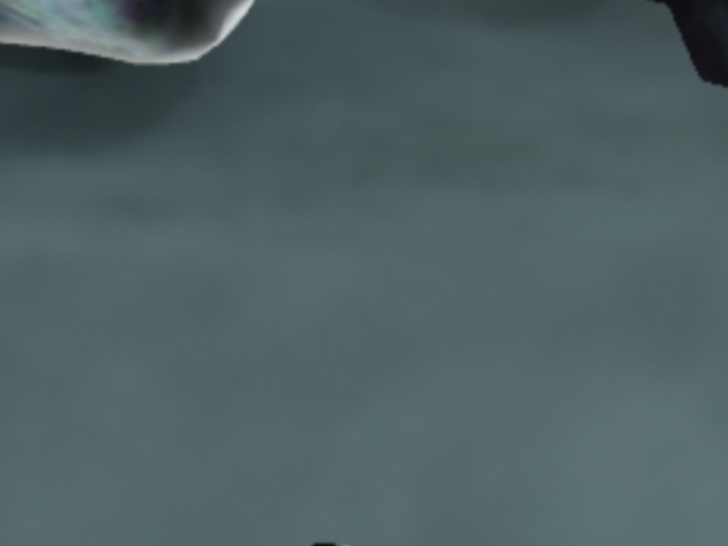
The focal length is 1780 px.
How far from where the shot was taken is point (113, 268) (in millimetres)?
315

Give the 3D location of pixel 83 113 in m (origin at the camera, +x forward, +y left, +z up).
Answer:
(0.322, 0.051, 0.029)

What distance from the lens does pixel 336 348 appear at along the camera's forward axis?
0.325 meters

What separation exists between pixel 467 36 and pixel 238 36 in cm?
4.3

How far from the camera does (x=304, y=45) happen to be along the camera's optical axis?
0.334 m

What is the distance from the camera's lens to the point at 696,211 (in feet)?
1.034

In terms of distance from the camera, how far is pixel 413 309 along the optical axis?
0.322 m

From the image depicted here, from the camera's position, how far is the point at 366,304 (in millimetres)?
321

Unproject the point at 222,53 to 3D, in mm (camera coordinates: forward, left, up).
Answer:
(333, 27, 41)

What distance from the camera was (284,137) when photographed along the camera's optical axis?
1.042 ft

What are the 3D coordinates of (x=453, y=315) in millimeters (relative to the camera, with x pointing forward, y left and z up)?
(323, -16, -8)

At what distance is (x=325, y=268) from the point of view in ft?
1.039

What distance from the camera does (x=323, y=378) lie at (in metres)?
0.327
